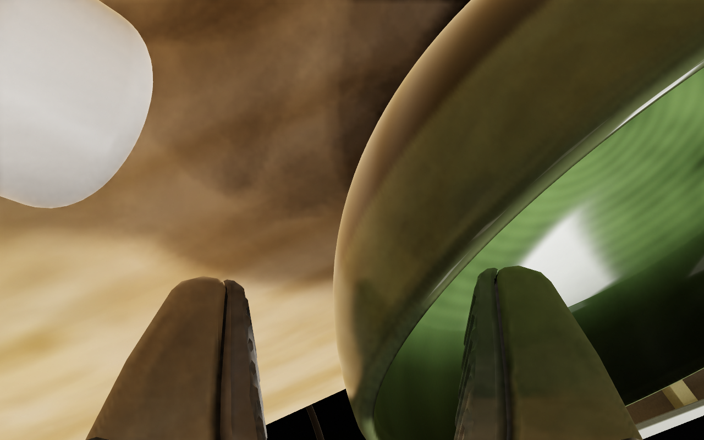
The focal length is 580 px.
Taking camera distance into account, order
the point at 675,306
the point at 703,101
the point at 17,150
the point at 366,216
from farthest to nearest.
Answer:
the point at 675,306 → the point at 703,101 → the point at 366,216 → the point at 17,150

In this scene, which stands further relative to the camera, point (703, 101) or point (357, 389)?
point (703, 101)

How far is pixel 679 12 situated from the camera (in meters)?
0.07

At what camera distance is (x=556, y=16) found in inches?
3.27

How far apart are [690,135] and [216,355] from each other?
16.1 cm

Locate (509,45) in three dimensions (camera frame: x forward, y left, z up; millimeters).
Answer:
(87, -24, 26)

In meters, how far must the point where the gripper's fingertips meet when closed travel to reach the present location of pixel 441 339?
0.06

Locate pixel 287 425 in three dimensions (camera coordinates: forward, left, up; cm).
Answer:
(100.1, 11.2, -35.8)

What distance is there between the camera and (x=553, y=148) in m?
0.07

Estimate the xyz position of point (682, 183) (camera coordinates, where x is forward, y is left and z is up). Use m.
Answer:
(0.199, -0.114, 0.012)

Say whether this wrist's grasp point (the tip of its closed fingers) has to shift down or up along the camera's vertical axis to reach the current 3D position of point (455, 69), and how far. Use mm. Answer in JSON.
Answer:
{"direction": "up", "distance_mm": 42}

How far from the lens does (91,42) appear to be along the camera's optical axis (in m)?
0.07

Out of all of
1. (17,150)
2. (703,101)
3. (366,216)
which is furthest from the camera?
(703,101)

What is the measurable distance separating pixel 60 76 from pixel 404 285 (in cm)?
5.7

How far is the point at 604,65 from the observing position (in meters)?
0.07

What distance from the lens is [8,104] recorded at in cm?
6.7

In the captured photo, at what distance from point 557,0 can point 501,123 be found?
0.067 feet

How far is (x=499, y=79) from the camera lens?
0.281 feet

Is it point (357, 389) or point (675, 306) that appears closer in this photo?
point (357, 389)

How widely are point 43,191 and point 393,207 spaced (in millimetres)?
53

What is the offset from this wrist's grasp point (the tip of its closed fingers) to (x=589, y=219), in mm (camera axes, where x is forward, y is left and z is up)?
(56, -82, 17)

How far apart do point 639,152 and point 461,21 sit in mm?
110

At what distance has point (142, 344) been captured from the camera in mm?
118

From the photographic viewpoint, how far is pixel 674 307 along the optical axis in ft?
0.72

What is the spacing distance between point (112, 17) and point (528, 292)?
97 mm

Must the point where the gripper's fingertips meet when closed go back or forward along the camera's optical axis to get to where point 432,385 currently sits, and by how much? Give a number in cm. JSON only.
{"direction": "forward", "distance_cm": 4.1}

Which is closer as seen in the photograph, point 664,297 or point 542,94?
point 542,94
